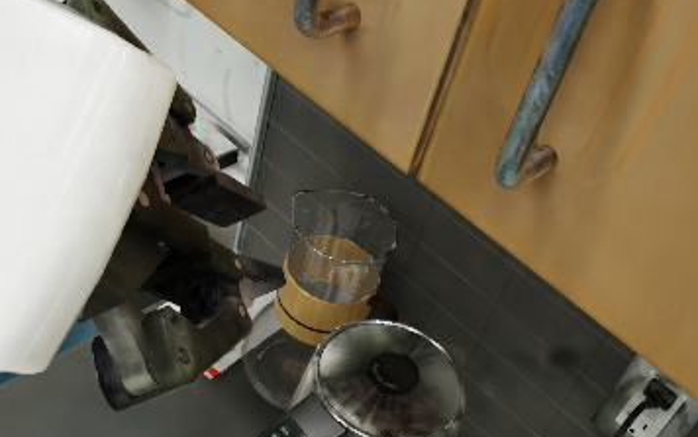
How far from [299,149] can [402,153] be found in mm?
533

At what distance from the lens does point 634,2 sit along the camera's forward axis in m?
0.326

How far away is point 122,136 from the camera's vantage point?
0.554 ft

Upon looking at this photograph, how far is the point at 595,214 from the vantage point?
1.204 ft

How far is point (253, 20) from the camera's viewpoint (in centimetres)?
46.2

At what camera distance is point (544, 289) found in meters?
0.798

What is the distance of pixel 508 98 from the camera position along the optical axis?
0.376 meters

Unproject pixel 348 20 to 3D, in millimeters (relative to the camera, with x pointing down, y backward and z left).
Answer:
(-82, -408, 0)

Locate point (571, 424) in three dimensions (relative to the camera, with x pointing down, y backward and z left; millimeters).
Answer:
(183, -832, -197)

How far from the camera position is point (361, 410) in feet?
2.172

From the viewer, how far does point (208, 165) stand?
0.343 meters

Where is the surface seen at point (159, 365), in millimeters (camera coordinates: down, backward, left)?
(42, -270, 53)

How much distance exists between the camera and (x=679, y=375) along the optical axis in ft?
1.201
